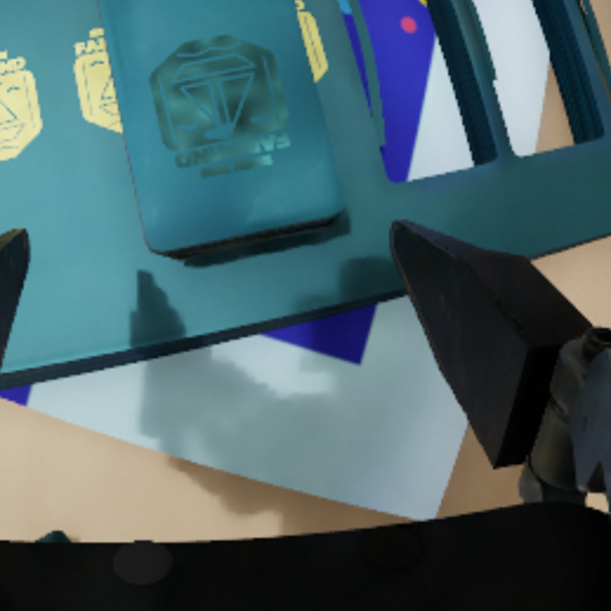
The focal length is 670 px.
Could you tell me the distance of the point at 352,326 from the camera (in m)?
0.230

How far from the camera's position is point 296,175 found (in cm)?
16.7

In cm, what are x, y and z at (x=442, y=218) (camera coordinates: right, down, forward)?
(4.4, -2.7, 21.3)

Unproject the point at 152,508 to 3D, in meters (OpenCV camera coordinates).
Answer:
(-0.051, 0.072, 0.224)

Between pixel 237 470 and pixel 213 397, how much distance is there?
27 millimetres

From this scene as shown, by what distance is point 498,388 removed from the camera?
91mm

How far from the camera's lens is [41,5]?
0.190 m

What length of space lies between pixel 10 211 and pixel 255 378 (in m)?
0.097

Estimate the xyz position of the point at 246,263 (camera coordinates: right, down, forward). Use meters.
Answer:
(-0.018, -0.013, 0.203)

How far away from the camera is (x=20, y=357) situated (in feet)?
0.633

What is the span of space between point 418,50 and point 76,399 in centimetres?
17.3

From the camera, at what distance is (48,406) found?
21.5 cm

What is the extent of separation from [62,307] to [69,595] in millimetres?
162

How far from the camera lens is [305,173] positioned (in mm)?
167

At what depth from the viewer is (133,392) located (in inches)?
8.63

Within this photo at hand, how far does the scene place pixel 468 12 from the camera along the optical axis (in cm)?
21.3
